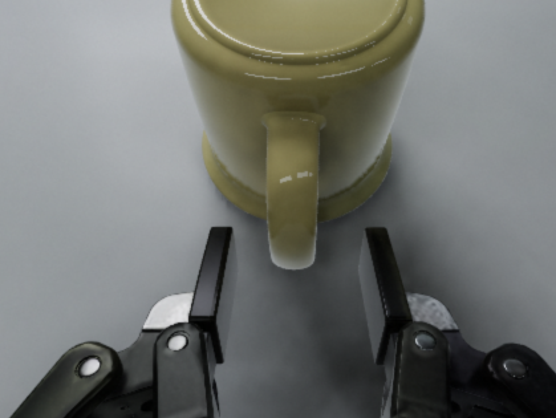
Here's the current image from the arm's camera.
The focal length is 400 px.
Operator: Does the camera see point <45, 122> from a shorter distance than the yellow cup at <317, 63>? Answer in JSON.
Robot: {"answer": false}
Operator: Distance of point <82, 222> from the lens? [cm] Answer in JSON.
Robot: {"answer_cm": 19.2}
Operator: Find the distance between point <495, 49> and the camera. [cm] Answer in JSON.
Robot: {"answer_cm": 23.1}
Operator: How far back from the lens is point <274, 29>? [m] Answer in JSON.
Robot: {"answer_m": 0.122}
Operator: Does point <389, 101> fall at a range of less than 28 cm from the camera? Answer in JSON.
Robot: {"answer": true}
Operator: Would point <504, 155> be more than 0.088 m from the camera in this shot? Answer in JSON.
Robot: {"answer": true}
